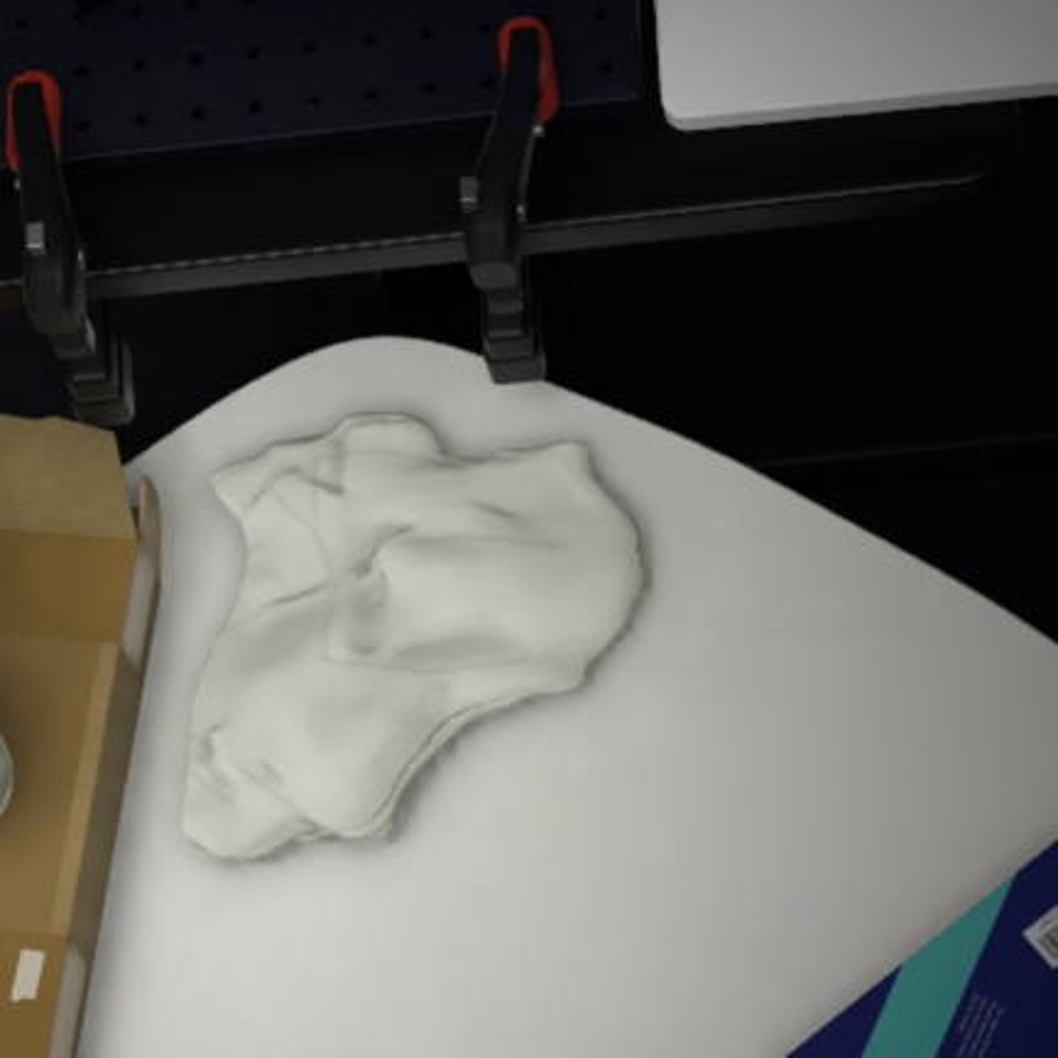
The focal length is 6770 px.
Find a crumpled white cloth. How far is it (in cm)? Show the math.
Location: (300, 733)
Edge pixels: (223, 626), (592, 661)
Size in pixels = √((592 − 223)² + (661 − 626)²) = 371 px
True size ≈ 15.9 cm
Distance = focal length × true size ÷ size in pixels = 6770 × 15.9 ÷ 371 = 290.1 cm
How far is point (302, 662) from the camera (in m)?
2.882
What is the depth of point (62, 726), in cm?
286.4
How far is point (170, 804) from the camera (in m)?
2.908
